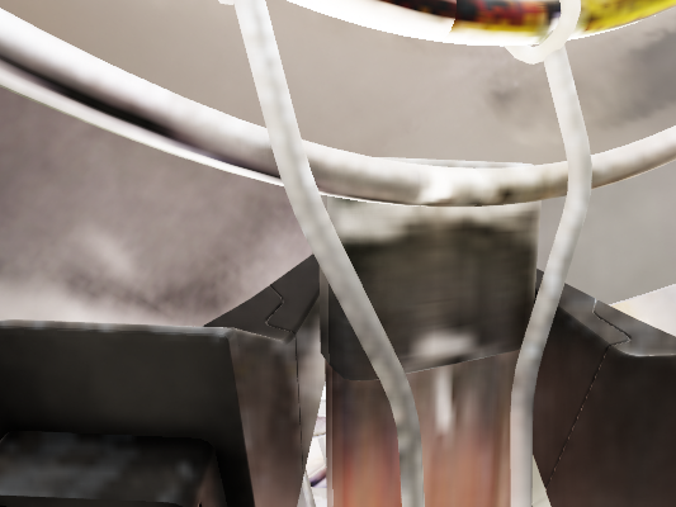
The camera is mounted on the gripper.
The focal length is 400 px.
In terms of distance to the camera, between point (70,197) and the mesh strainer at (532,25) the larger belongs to point (70,197).
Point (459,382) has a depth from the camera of 2.9 in.
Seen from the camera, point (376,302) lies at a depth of 2.5 in.
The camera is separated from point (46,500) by 1.6 in.
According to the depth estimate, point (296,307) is 2.8 in from the camera.
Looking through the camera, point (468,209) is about 2.7 in away.
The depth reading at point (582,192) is 2.3 in.
